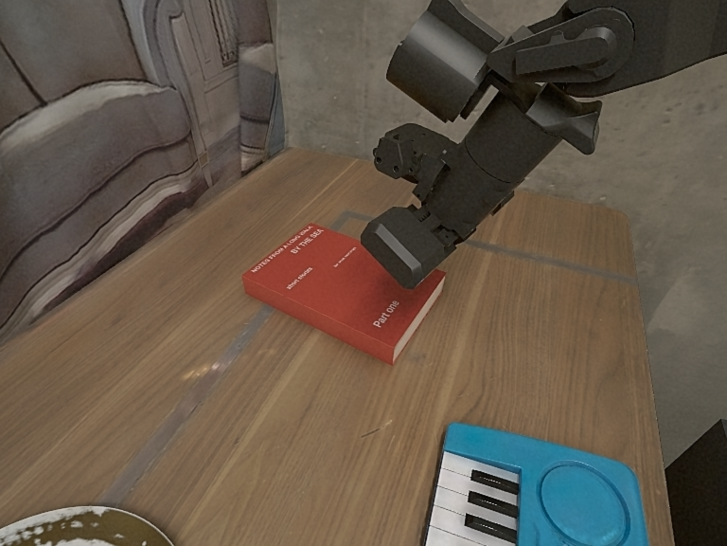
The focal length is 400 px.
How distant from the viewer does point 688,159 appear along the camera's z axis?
0.678 metres

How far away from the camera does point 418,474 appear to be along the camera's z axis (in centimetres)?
38.7

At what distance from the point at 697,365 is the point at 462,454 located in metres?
0.839

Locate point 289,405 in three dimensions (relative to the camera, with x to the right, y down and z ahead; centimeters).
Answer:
(-8.2, 14.6, 44.2)

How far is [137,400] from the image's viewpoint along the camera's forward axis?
444mm

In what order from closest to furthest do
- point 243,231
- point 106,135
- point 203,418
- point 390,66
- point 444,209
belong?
point 390,66
point 444,209
point 203,418
point 106,135
point 243,231

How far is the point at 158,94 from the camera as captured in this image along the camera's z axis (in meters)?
0.609

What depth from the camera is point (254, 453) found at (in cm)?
40.0

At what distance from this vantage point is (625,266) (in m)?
0.635

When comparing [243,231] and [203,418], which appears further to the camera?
[243,231]

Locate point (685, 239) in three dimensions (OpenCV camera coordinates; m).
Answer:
(0.605, -0.063, 0.752)

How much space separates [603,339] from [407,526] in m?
0.347

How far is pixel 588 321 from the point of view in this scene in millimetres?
543

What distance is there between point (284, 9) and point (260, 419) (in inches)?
30.72

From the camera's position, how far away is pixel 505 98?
269 millimetres

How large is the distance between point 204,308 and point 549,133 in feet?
1.540

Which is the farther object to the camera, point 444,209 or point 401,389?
point 401,389
